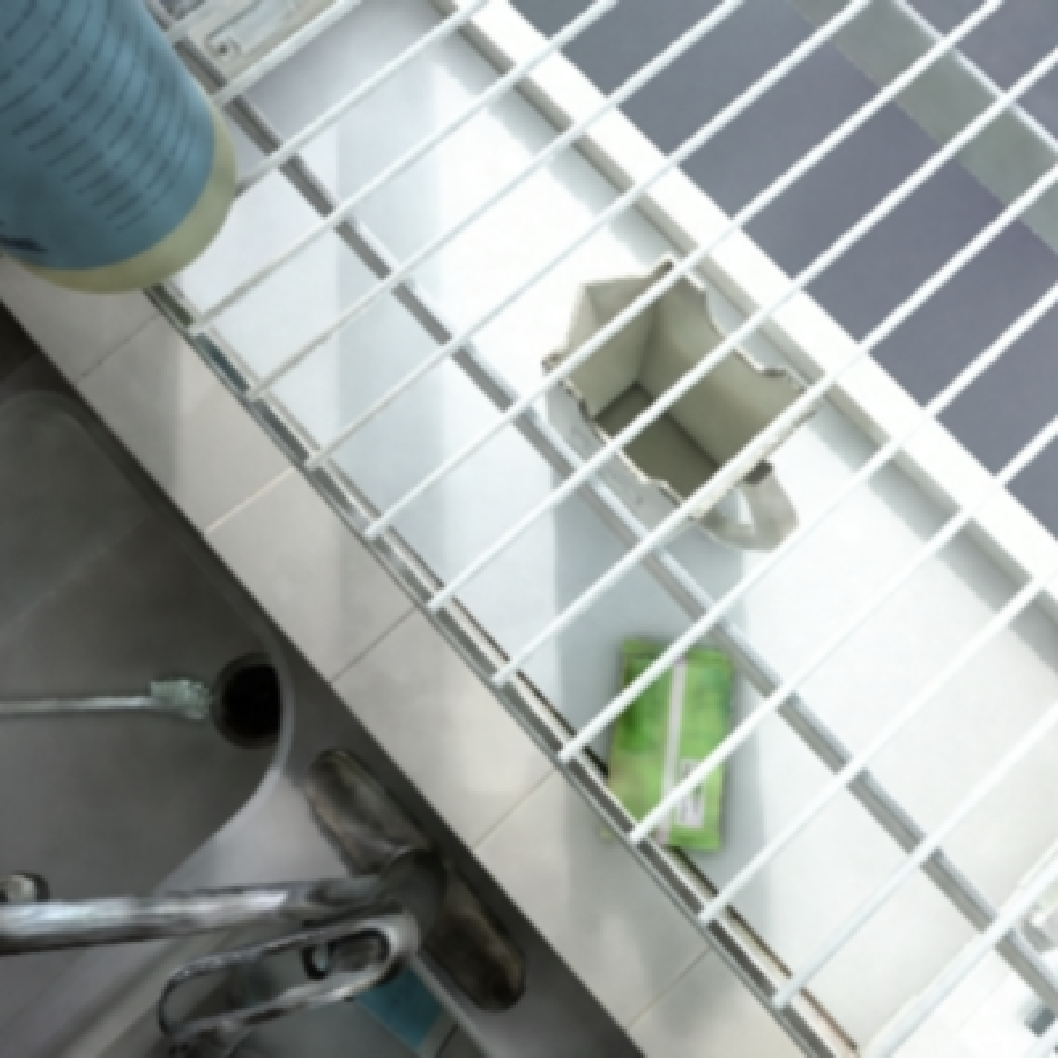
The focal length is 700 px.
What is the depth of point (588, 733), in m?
0.176
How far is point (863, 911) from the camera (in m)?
0.170
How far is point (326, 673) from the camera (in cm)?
50.3
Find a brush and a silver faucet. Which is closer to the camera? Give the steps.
Brush: pixel (173, 696), depth ~ 81.4 cm
Silver faucet: pixel (485, 956), depth ~ 54.5 cm
Depths: 54.5 < 81.4
Closer: silver faucet
